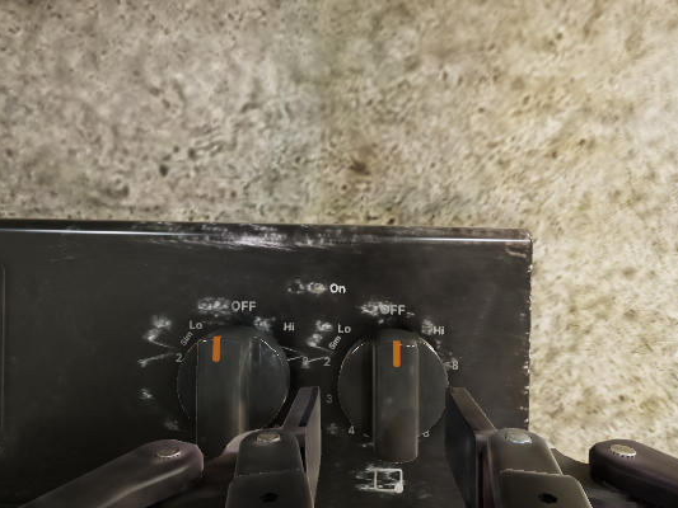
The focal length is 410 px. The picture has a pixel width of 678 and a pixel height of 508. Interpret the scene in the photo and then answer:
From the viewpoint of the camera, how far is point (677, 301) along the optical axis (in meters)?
0.28

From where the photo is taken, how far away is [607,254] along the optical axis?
0.900 ft

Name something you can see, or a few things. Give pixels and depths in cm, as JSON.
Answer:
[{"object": "stove knob", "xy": [241, 389], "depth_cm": 17.1}]

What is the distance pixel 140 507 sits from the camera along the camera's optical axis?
71 mm

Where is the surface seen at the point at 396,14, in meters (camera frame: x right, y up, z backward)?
(0.035, 0.147, -0.247)

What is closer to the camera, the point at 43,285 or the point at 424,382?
the point at 424,382

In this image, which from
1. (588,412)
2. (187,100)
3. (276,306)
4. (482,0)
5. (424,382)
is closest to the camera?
(424,382)

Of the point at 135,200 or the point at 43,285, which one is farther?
the point at 135,200

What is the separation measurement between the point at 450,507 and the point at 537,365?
0.15 m

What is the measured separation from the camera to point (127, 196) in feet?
0.95

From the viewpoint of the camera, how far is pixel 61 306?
0.21 meters

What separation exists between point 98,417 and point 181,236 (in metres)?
0.10

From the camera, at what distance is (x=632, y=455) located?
7.4 cm

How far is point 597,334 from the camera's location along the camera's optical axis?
290 millimetres

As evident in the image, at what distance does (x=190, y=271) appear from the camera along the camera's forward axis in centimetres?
20.4

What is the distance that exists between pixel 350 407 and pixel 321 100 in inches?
7.37

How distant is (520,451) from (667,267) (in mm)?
279

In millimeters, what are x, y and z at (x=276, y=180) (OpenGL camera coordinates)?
(-42, 50, -278)
